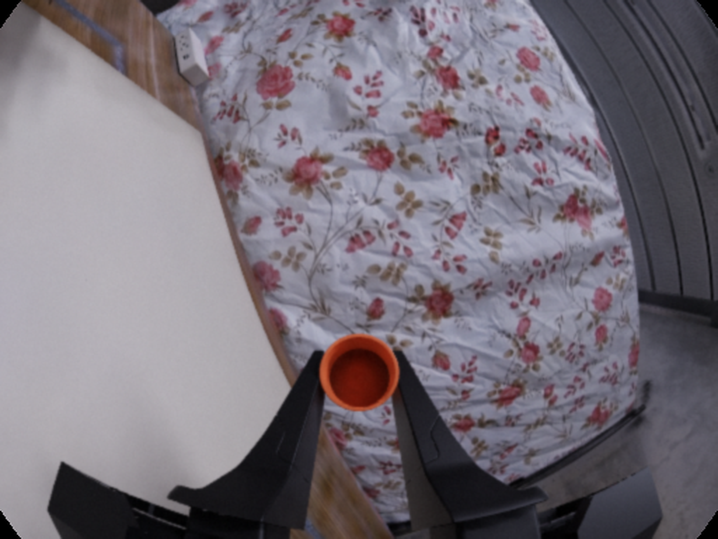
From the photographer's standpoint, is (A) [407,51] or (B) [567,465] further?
(B) [567,465]

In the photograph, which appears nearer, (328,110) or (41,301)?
(41,301)

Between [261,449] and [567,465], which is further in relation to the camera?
[567,465]

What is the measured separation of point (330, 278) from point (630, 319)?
0.79 meters

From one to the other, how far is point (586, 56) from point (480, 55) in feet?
3.48

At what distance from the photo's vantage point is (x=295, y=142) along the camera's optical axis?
49.7 cm

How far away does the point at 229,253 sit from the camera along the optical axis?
0.45m

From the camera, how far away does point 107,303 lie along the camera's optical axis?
18.0 cm

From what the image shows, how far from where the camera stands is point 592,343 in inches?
21.80

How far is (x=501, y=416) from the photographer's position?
0.57 metres

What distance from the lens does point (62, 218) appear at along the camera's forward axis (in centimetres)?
14.9

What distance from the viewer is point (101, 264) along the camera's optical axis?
186mm

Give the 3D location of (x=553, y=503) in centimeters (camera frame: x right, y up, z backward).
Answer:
(54.9, -65.9, -52.7)

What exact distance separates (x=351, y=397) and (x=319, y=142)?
480 mm

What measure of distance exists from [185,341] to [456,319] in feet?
1.56

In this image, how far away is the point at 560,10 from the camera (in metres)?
0.81

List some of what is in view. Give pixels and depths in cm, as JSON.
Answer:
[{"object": "white power socket box", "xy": [183, 42], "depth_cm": 44.6}]

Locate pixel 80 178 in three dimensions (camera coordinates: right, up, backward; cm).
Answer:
(-24.9, 8.1, -17.5)
